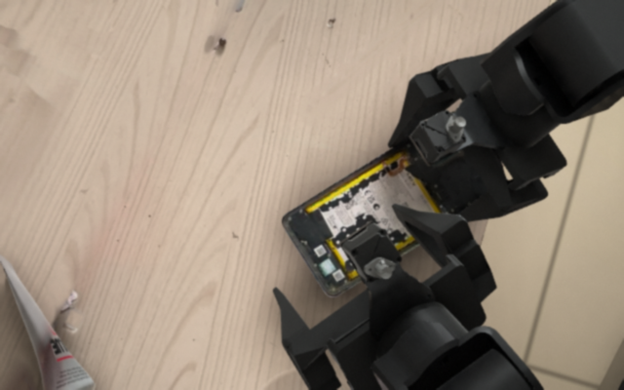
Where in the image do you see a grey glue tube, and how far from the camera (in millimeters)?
(51, 361), 1117 millimeters

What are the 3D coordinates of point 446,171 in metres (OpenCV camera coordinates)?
(0.102, -0.018, 1.145)

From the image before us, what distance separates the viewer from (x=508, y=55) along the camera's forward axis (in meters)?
1.039

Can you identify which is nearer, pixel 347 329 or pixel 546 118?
pixel 347 329

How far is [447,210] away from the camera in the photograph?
1.139 meters

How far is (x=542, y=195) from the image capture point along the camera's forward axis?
1108 millimetres

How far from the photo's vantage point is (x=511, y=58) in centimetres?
103.8

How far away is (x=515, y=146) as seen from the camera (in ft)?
3.496

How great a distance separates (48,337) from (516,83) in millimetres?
395

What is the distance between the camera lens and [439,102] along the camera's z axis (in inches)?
44.74

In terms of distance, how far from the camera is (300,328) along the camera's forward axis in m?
0.968

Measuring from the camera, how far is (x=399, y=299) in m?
0.944

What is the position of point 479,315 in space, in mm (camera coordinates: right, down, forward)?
(111, 80, 998)

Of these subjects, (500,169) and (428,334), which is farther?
(500,169)

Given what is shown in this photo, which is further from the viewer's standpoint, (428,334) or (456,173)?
(456,173)

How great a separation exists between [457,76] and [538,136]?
0.071 meters

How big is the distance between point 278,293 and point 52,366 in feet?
0.669

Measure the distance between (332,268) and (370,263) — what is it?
23.3cm
